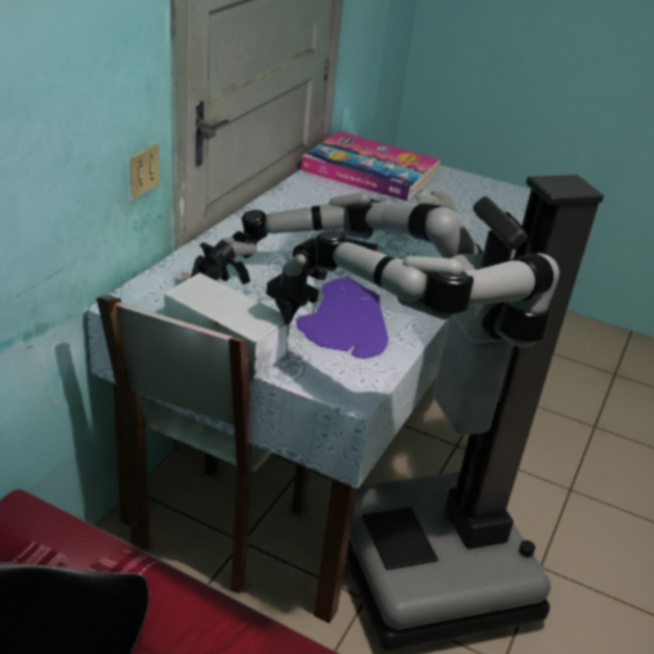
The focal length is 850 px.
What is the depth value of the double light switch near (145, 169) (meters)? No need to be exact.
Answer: 2.1
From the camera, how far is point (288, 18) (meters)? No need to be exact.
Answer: 2.6
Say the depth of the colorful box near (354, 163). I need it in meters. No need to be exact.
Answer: 2.9
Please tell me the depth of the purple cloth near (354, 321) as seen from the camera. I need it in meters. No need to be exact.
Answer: 2.1
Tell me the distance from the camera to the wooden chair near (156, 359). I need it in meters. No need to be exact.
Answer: 2.0
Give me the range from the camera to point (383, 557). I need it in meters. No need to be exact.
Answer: 2.3
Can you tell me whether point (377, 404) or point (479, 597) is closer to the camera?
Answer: point (377, 404)
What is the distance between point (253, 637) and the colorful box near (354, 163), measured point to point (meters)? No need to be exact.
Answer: 1.6
